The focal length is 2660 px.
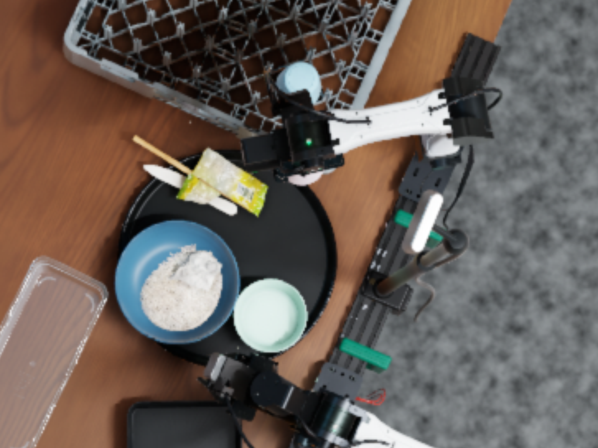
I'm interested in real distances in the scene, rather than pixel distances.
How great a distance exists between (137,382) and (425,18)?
773 mm

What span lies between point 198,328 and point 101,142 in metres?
0.348

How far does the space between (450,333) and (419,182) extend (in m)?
0.830

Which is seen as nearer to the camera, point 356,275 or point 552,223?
point 356,275

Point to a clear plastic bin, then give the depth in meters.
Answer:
(28, 348), 4.336 meters

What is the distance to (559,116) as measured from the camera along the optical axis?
520.6 cm

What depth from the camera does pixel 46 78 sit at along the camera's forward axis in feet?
14.408

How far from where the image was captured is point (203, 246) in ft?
14.303

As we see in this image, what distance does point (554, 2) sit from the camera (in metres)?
5.231

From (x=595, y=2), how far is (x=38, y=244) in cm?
141.8

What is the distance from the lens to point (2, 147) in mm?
4374

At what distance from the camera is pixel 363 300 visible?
4362 millimetres

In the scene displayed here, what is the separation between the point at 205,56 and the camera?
4392 mm

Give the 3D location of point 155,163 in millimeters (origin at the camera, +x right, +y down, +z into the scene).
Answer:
(-236, -99, 4386)

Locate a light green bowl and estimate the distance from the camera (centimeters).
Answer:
(280, 326), 436.0 centimeters

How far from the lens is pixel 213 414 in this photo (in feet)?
14.243

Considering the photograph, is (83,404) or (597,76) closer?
(83,404)

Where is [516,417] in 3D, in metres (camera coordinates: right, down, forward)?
(0.420, 0.374, 5.135)

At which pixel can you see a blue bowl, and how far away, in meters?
(168, 238), 4.356 meters

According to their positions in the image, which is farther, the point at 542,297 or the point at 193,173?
the point at 542,297
